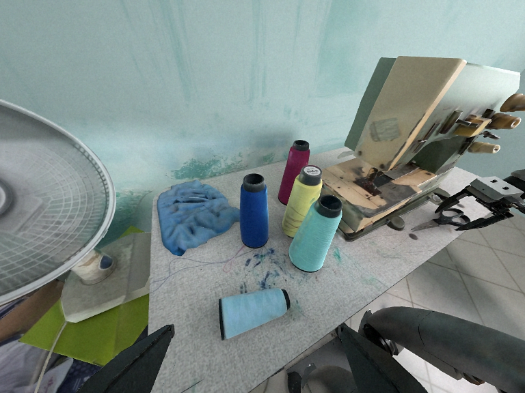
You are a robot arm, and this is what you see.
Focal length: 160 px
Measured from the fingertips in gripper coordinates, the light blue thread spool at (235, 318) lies 3 cm to the left, 13 cm down and 13 cm forward.
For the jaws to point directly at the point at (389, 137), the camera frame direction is up.
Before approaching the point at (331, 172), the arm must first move 18 cm to the right and 7 cm up.
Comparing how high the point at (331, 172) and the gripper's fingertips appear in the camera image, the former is higher.
